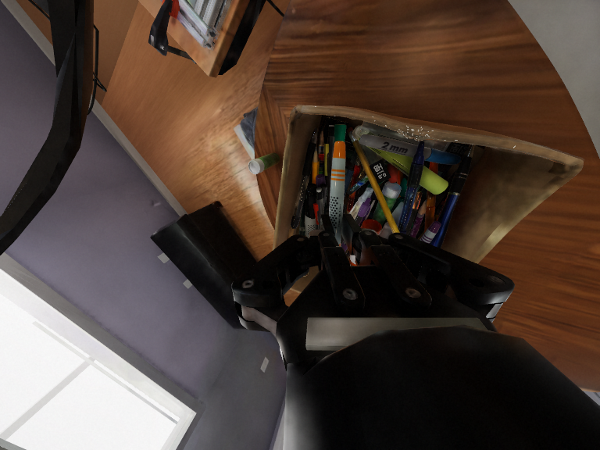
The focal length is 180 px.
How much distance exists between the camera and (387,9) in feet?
0.584

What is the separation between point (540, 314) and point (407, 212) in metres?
0.298

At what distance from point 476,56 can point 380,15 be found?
101mm

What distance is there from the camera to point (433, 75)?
190mm

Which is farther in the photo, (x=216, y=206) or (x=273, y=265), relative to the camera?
(x=216, y=206)

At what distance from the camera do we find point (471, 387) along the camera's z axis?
2.9 cm

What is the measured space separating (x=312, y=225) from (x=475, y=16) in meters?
0.257

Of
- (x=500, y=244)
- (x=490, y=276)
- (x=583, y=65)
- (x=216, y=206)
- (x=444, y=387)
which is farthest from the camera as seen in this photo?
(x=216, y=206)

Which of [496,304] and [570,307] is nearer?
[496,304]

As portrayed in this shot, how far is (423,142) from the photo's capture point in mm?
171

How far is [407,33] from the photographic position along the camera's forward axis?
0.594 ft

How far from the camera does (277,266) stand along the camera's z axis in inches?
3.78

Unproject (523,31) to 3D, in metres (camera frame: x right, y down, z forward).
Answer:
(0.197, -0.171, 0.159)

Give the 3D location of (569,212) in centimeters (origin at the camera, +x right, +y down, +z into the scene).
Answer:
(31.1, -1.4, 20.9)

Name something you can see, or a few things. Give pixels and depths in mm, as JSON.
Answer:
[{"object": "green cylinder", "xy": [262, 165], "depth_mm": 240}, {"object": "marker", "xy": [340, 186], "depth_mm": 146}, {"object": "yellow pencil", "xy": [384, 208], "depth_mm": 213}, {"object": "blue pen", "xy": [418, 159], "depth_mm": 176}]

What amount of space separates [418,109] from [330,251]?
217 mm

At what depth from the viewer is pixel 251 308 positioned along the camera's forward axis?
83mm

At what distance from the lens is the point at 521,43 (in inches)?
6.40
